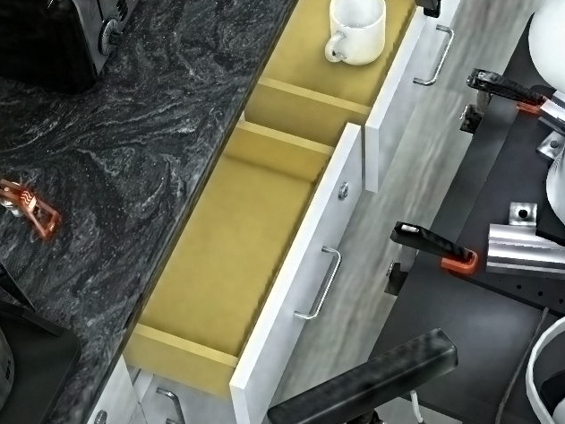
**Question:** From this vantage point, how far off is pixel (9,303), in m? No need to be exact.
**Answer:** About 1.6m from the camera.

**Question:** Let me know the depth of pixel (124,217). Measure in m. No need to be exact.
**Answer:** The depth is 1.7m.

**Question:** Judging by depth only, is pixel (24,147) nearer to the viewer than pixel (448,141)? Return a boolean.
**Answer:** True

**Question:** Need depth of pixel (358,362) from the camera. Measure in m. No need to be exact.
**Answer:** Its depth is about 2.6m.

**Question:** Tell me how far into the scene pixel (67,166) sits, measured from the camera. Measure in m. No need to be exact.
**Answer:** Around 1.8m.

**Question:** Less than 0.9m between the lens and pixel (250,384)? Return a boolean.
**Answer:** False

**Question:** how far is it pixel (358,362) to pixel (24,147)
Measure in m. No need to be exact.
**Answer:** Roughly 1.0m.

